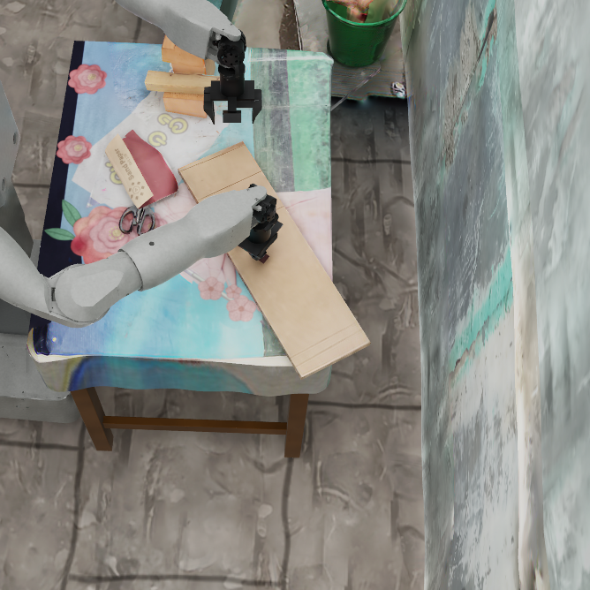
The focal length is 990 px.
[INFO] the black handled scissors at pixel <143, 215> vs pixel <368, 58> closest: The black handled scissors at pixel <143, 215>.
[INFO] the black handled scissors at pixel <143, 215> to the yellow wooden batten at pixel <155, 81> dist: 0.35 metres.
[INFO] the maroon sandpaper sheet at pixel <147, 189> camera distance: 2.36 metres.
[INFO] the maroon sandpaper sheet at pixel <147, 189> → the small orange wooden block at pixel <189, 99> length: 0.27 metres.
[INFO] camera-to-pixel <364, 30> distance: 3.35 metres.
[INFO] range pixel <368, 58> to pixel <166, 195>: 1.42 metres.
